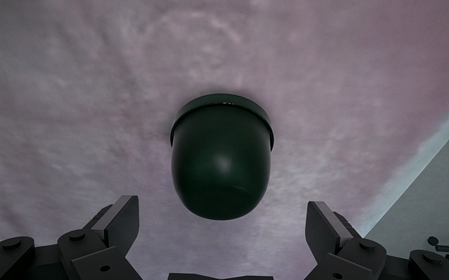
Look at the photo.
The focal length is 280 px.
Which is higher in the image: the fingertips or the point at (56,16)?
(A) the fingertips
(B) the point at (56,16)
(B)
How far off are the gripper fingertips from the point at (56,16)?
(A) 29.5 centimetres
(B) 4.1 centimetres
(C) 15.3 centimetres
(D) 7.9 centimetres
(C)
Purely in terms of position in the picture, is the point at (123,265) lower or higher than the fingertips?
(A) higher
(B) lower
(B)
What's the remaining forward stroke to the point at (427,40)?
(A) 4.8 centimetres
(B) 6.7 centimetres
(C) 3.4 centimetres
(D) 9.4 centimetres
(A)
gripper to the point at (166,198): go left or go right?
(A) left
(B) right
(A)
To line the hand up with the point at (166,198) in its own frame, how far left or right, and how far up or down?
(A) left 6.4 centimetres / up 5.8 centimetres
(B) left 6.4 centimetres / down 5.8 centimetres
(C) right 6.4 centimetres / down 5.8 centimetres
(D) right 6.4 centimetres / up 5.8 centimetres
(B)
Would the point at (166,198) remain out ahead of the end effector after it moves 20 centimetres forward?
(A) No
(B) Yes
(A)
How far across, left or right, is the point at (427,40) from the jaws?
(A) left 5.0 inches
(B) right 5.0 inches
(B)
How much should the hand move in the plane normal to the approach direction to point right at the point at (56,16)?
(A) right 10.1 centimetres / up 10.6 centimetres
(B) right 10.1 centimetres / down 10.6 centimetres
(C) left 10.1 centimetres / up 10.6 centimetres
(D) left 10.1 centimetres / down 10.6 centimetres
(C)
